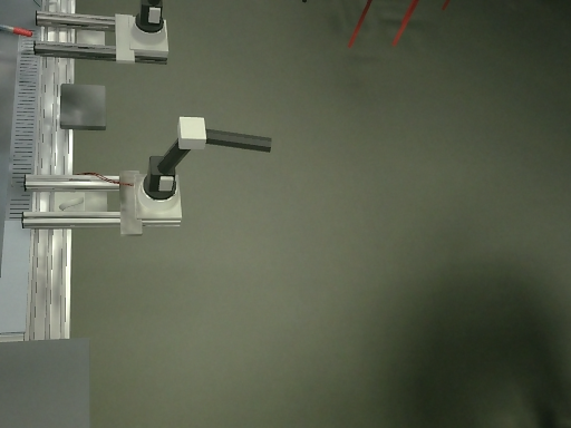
[INFO] the spot at 8,23 distance from viewpoint: 174 cm
[INFO] the spot at 55,17 distance from viewpoint: 176 cm
[INFO] the spot at 16,71 distance from viewpoint: 166 cm
